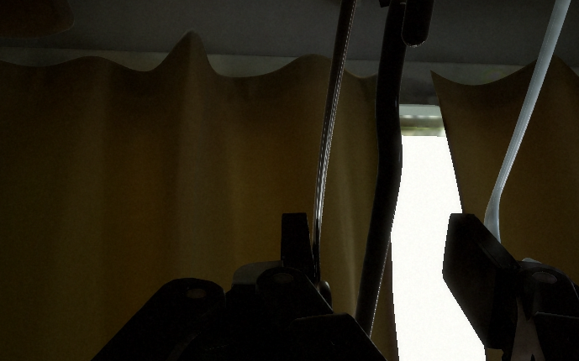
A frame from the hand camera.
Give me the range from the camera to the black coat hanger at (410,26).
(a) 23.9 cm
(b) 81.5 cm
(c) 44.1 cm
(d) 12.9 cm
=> (d)
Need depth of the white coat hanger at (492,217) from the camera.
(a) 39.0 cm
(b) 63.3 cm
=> (a)
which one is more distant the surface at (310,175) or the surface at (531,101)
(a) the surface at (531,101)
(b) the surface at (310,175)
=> (b)
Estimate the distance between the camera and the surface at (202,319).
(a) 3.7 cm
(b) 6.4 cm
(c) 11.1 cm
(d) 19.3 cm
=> (c)
